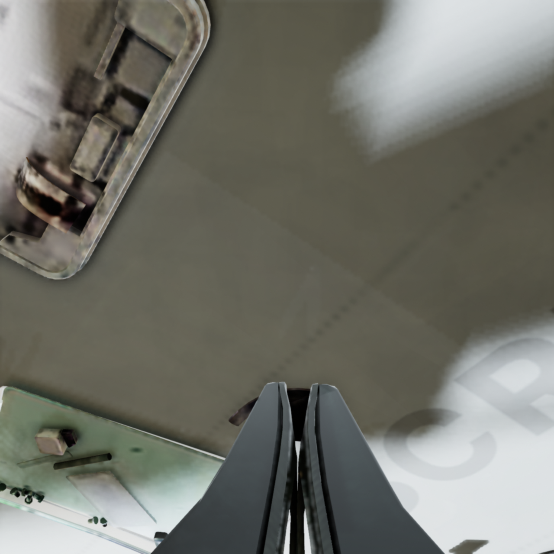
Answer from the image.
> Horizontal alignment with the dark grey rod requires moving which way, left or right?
Left
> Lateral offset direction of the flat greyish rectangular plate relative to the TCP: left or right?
Left
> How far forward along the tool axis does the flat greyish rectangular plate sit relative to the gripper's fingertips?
About 4.1 cm
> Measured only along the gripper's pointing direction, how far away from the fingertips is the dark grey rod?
About 4.0 cm
